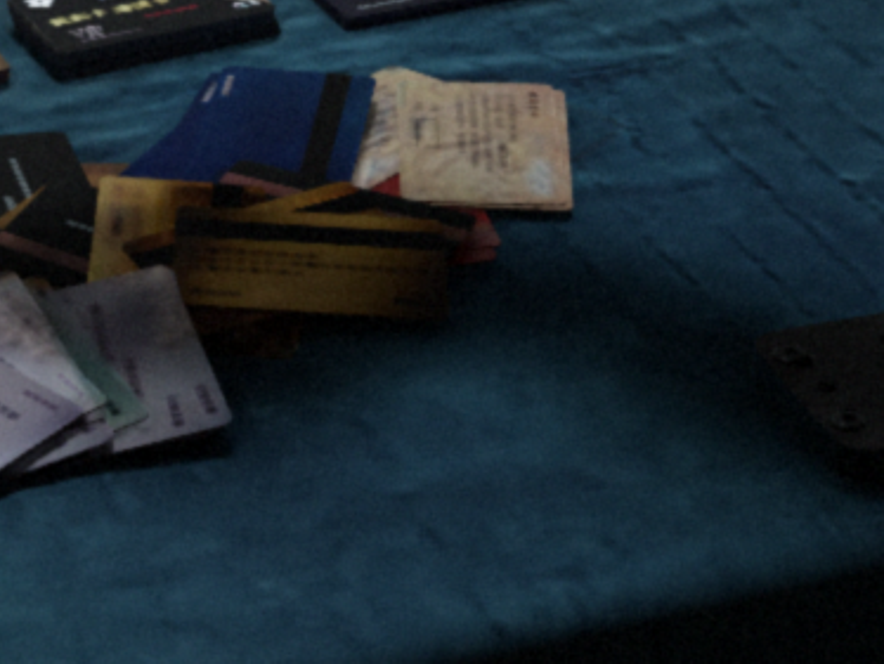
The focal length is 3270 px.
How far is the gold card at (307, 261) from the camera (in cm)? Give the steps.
Physical size ~ 8.6 cm
Endpoints: (172, 254), (446, 270)
Size in pixels = sqrt((446 - 172)**2 + (270 - 254)**2) = 274 px
Depth = focal length * physical size / size in pixels = 3270 * 8.6 / 274 = 102.6 cm
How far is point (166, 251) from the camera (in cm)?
103.1
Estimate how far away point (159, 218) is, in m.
1.049
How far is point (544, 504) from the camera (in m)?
0.921
